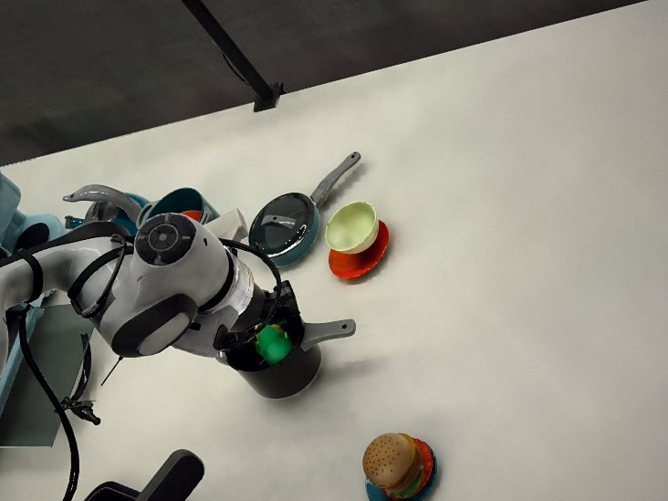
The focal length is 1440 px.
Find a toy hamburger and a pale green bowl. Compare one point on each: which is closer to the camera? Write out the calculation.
Toy hamburger: at (391, 454), depth ~ 171.3 cm
Pale green bowl: at (347, 230), depth ~ 203.7 cm
Depths: 171.3 < 203.7
Answer: toy hamburger
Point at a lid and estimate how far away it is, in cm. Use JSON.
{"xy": [283, 234], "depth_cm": 208.0}
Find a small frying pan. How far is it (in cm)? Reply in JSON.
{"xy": [341, 170], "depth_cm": 210.2}
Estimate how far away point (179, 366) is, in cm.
210.6
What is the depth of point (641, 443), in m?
1.614
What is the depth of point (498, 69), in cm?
206.8
